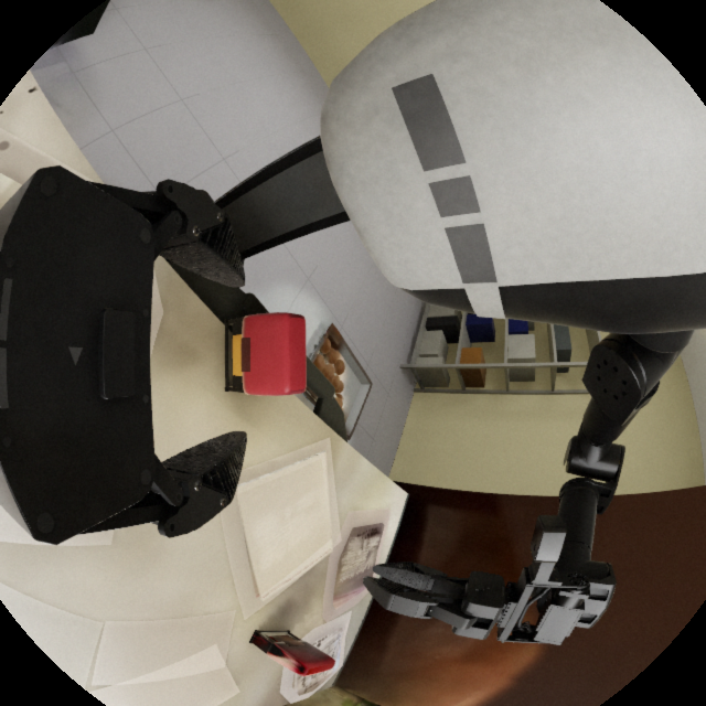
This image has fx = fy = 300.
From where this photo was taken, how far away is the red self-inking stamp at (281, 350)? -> ~22.6 cm.
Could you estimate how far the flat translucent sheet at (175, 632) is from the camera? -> ~16.8 cm.
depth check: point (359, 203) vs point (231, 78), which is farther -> Point (231, 78).
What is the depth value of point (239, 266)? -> ~16.2 cm.
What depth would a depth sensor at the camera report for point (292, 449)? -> ~34.4 cm.
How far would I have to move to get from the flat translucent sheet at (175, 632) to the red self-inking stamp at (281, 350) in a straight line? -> ~32.4 cm.
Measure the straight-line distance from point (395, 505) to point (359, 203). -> ~59.8 cm.
